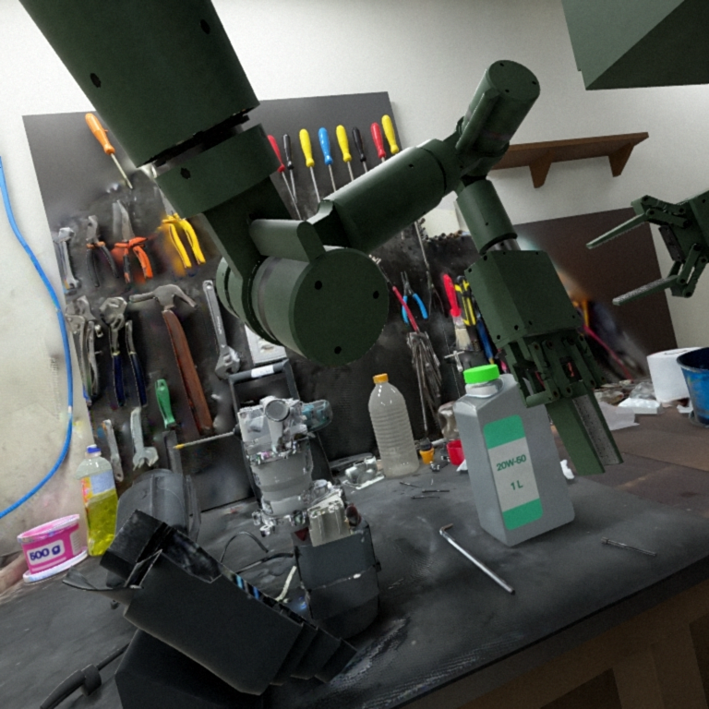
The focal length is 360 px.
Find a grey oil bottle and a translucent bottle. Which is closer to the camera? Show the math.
Grey oil bottle: pixel (509, 460), depth ≈ 44.7 cm
Translucent bottle: pixel (394, 447), depth ≈ 75.6 cm
Comparison: 44.7 < 75.6
Closer to the camera: grey oil bottle
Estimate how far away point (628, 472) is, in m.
0.564
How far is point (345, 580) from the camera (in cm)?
35.7
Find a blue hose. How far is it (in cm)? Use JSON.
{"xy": [46, 283], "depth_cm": 78.3}
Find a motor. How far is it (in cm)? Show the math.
Location: (343, 567)
Opposite edges: (269, 450), (369, 625)
Apparent size = √((369 - 269)² + (625 - 450)²) = 202 px
Physical size ≈ 20.4 cm
Depth = focal length × physical size / apparent size = 360 × 20.4 / 202 = 36.4 cm
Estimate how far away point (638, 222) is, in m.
0.508
